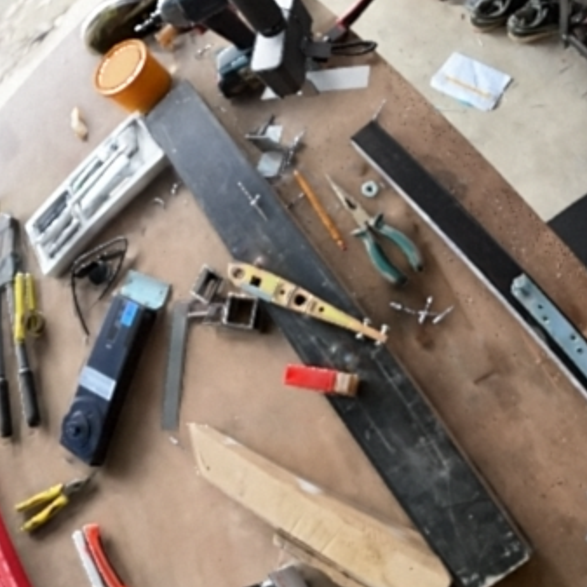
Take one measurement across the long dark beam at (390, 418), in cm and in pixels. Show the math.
Physical size ≈ 41.6 cm
Edges: (321, 318), (500, 578)
Apparent size = √((500 - 321)² + (578 - 318)²) = 316 px
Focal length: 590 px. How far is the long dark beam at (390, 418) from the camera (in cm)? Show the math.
Depth = focal length × physical size / apparent size = 590 × 41.6 / 316 = 77.7 cm
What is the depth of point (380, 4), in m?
1.943
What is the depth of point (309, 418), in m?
0.835
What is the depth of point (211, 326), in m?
0.903
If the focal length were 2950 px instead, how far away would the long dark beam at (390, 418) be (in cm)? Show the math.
Depth = focal length × physical size / apparent size = 2950 × 41.6 / 316 = 388.4 cm
